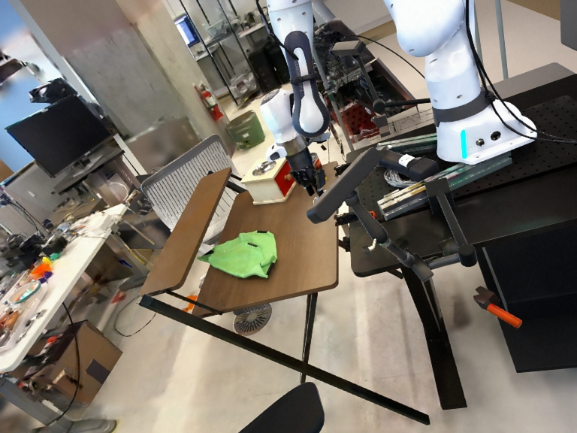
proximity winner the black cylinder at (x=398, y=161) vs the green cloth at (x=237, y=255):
the black cylinder
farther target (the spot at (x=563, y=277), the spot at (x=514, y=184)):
the spot at (x=563, y=277)
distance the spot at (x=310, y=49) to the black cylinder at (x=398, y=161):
37.5 cm
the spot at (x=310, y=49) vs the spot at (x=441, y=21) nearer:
the spot at (x=441, y=21)
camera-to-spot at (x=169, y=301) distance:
243.6 cm
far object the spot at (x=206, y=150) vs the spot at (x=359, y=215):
the spot at (x=206, y=150)
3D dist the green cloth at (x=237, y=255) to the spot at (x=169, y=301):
142.6 cm
